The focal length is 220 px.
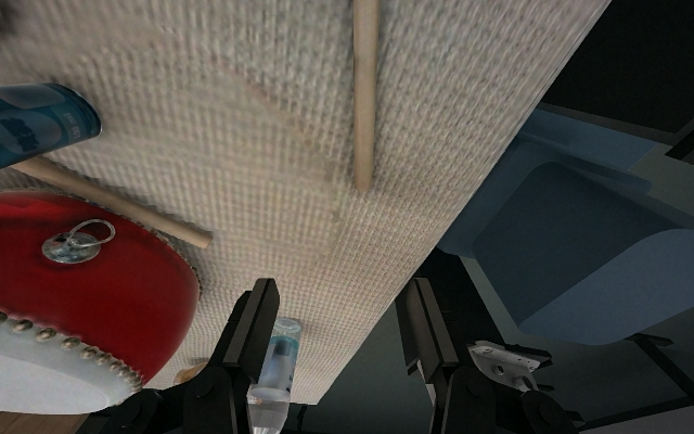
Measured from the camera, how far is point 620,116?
0.210m

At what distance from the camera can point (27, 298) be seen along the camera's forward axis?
0.146 meters

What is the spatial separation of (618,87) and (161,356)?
1.758ft

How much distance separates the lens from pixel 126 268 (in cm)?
18.9

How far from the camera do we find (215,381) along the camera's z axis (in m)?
0.069

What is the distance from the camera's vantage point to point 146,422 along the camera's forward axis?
61 millimetres

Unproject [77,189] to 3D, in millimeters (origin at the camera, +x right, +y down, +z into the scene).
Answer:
(-245, -25, 197)

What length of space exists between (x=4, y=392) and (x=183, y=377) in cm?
30.0

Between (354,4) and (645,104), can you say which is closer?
(354,4)

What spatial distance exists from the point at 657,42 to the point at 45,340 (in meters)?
0.547

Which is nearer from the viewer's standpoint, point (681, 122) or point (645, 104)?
point (681, 122)

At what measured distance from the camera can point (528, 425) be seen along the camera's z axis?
0.201 feet

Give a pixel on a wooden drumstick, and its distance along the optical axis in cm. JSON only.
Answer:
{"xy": [364, 73], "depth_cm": 13.9}

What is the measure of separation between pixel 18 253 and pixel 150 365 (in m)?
0.138

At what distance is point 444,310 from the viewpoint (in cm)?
9.3

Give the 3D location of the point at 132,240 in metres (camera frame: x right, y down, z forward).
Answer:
(-0.203, 0.022, 0.205)

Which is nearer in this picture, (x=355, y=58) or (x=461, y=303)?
(x=355, y=58)

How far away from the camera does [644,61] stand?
0.664 feet
